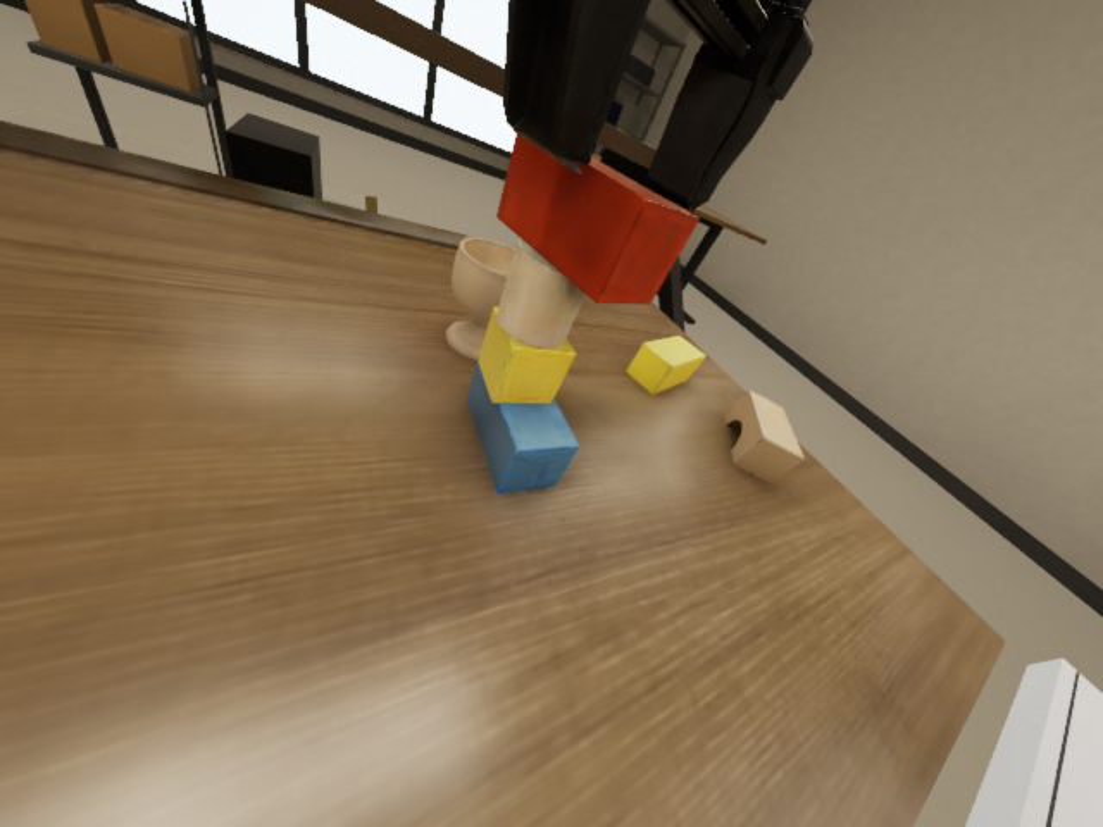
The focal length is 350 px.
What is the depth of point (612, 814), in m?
0.092
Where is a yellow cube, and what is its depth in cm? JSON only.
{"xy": [516, 371], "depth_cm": 13.6}
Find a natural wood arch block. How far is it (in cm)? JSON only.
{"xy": [769, 453], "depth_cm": 22.2}
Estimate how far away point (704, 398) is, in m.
0.291
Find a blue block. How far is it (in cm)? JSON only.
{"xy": [548, 448], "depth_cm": 13.9}
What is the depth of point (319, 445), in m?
0.137
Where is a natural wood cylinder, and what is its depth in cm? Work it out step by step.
Location: (548, 317)
Opposite edges: (518, 340), (553, 266)
Span in pixels = √((553 − 518)² + (340 − 266)²) = 82 px
Real span ≈ 3.0 cm
Depth = focal length × real span / span in pixels = 350 × 3.0 / 82 = 12.8 cm
